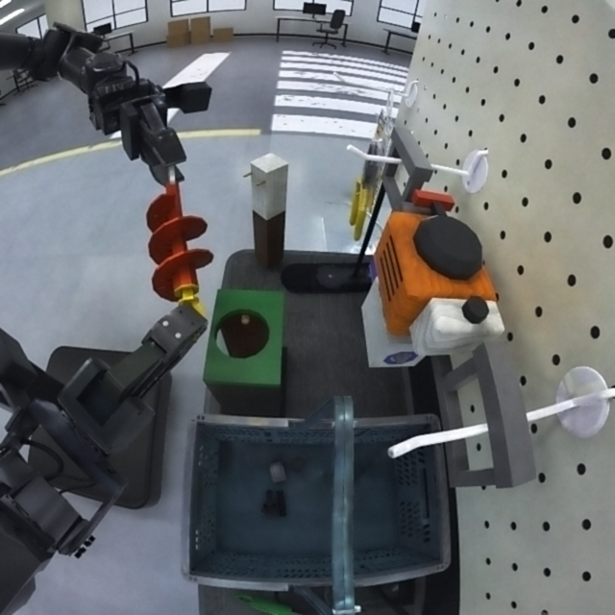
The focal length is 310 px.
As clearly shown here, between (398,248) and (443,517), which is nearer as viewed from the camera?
(398,248)

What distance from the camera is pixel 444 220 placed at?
13.9cm

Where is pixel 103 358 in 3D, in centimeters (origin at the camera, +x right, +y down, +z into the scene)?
(-78.7, 19.8, 98.6)

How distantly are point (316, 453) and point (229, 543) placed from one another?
0.658 ft

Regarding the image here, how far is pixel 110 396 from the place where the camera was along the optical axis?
0.178m

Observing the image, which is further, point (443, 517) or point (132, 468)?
point (132, 468)

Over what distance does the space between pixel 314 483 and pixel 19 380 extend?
0.407 meters

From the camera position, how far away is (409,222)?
0.149 m

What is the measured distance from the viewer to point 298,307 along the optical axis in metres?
0.587

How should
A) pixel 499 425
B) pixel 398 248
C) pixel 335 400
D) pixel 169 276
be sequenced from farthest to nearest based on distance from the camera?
pixel 169 276 > pixel 335 400 > pixel 398 248 > pixel 499 425

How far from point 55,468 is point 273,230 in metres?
1.128

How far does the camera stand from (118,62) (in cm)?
31.9

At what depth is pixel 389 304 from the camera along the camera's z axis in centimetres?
15.5

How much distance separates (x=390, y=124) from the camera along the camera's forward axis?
0.309m

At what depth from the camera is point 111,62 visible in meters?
0.308

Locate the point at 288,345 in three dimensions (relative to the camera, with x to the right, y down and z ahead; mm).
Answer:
(-33, 68, 541)

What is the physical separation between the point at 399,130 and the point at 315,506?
18.76 inches
